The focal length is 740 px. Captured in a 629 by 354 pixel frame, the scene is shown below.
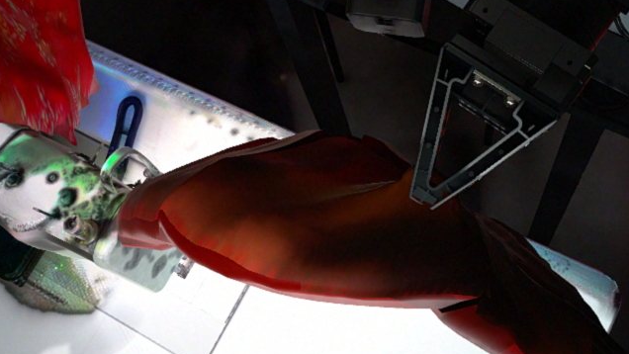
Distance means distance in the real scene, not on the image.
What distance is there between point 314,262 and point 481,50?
0.134 meters

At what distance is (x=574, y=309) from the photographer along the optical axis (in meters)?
0.465

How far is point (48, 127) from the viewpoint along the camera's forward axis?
0.705 meters

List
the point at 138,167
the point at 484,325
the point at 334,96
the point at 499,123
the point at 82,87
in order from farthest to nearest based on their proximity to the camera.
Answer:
1. the point at 334,96
2. the point at 138,167
3. the point at 82,87
4. the point at 484,325
5. the point at 499,123

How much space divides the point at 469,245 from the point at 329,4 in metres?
1.056

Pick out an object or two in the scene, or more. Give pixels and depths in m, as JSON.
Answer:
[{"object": "blue thread snips", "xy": [138, 108], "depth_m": 0.943}]

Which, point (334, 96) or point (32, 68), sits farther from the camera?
point (334, 96)

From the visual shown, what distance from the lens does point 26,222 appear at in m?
0.653

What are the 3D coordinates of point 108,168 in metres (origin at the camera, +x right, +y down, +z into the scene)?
(-0.179, -0.007, 0.637)

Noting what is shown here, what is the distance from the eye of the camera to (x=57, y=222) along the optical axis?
2.125ft

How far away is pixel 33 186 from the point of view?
2.188 ft

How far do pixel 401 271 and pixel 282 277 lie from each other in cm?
6.1

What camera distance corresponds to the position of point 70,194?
0.656 metres

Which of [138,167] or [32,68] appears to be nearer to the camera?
[32,68]

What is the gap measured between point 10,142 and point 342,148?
375 millimetres

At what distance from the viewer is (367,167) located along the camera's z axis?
0.446 metres

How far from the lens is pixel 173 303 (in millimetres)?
858

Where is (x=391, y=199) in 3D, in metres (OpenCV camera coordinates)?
(0.040, 0.012, 0.387)
